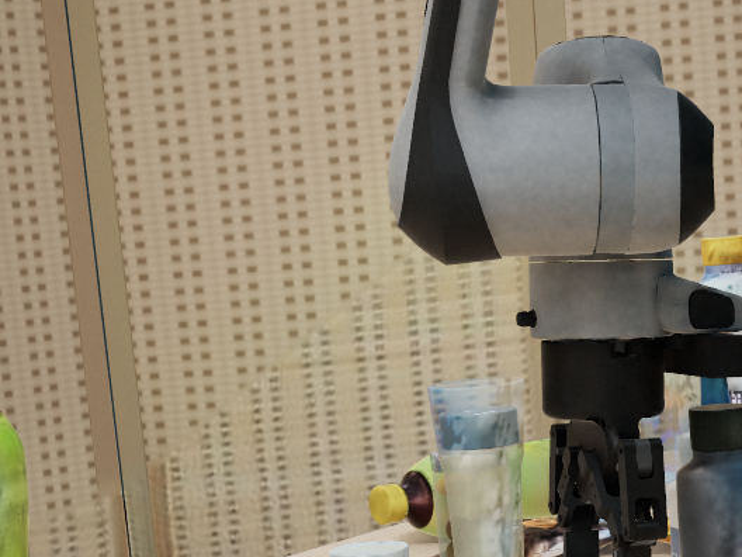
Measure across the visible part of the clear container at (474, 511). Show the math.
Physical size ≈ 4.3 cm
Opposite edges: (454, 556), (524, 550)
Size in the image = √((524 − 454)² + (556 − 550)²) = 70 px
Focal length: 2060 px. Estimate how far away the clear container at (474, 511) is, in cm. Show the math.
Distance from the camera = focal length × physical size ÷ size in the image = 2060 × 4.3 ÷ 70 = 126.5 cm
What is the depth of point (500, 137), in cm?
111.7
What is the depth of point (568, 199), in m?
1.122
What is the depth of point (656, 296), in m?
1.227
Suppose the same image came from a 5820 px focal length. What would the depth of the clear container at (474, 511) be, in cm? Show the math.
Distance from the camera = focal length × physical size ÷ size in the image = 5820 × 4.3 ÷ 70 = 357.5 cm
